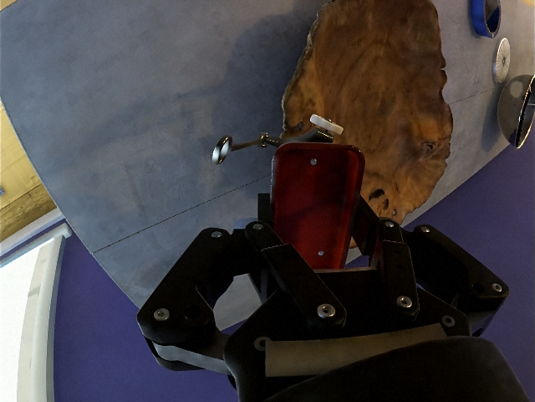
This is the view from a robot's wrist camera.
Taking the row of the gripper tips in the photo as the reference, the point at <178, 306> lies below it.
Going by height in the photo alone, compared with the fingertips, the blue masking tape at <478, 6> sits higher.
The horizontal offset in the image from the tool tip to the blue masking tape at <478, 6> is 303 mm to the right.
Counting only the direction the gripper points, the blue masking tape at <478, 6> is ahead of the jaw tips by 196 mm.
